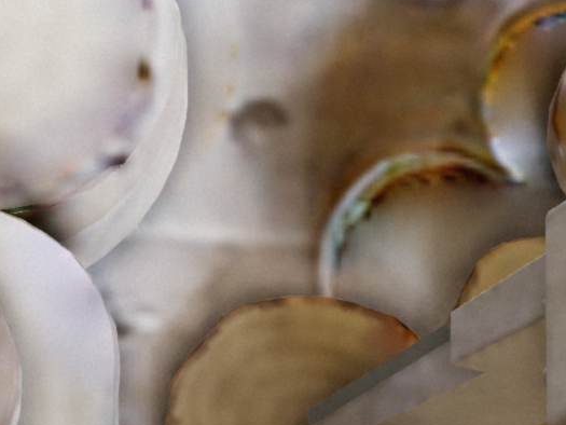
Tell me how far it is between the spot at pixel (142, 113) and the spot at pixel (348, 167). Give it in metres. Leave out the unit.
Answer: 0.032
From this vantage point, how far off is the spot at pixel (142, 113)? Give it in metres. Leave out the unit.
Answer: 0.468
Camera-to-spot at pixel (63, 210) range? Give it in metres. Leave out the unit.
Answer: 0.462
Where along the depth axis is the spot at pixel (137, 48), counting from the camera? Give it in metres. Leave out the unit.
Answer: 0.472
What's the range from the camera to the spot at pixel (175, 323)? Give it in metres. Leave out the unit.
Answer: 0.473
Are the camera and the spot at pixel (358, 318) separated by more than 0.2 m? Return a boolean.
Answer: true
Say how far the spot at pixel (175, 323) is from the spot at pixel (63, 210). Give it in metres. Leave out the unit.
Answer: 0.023
